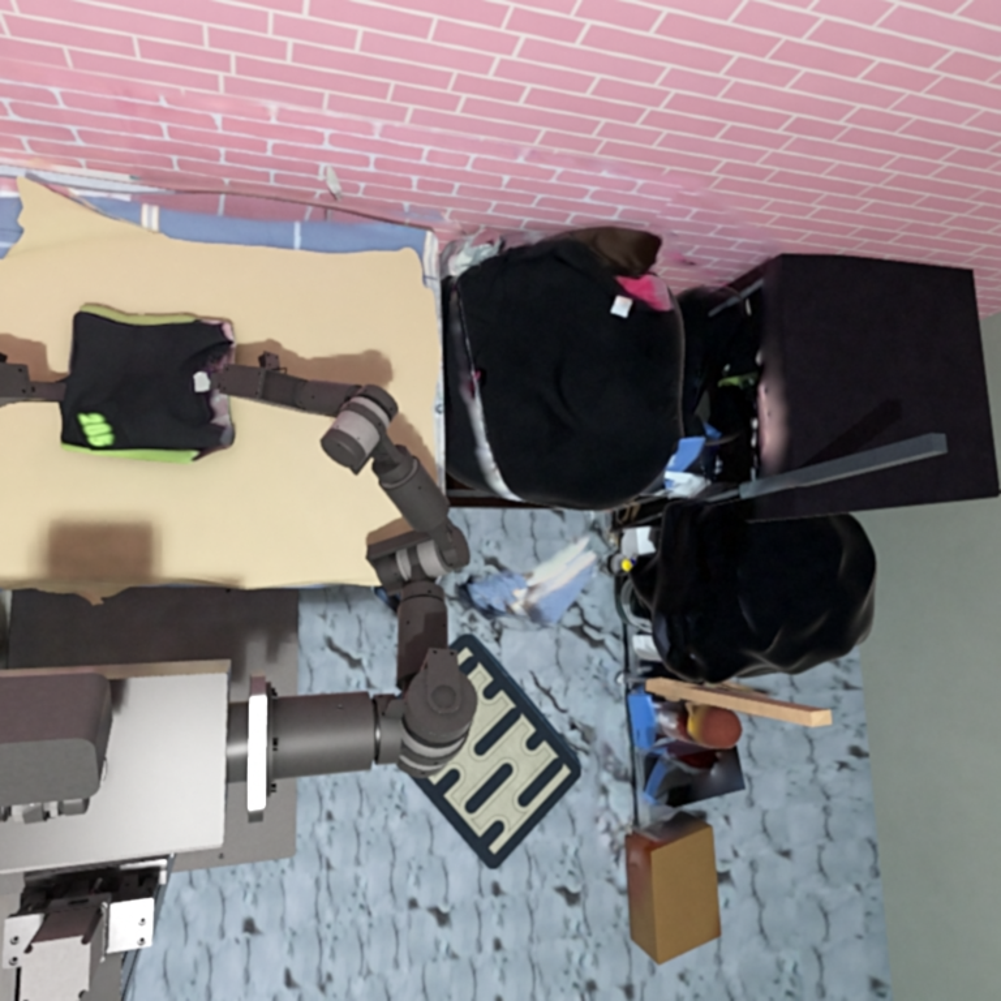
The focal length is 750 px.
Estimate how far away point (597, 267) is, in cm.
147.8
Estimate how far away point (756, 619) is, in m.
1.62
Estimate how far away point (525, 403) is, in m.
1.53
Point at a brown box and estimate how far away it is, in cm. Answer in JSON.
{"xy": [657, 871], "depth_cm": 196.6}
